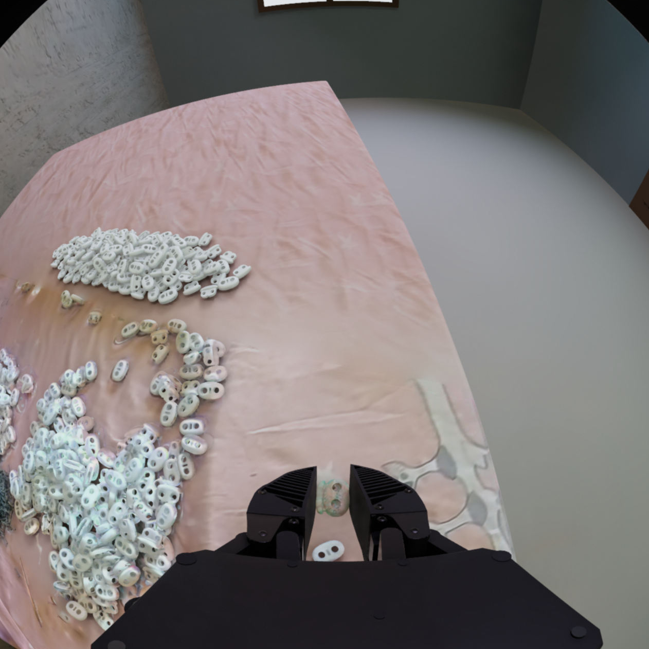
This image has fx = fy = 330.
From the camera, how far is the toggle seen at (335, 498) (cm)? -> 16.1 cm
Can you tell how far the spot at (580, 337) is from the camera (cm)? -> 106.8 cm
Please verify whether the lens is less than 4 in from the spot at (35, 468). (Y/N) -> N
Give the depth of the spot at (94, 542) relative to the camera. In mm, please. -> 173 mm
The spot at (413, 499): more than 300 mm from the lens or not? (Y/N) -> N
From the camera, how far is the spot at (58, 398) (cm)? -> 25.3 cm
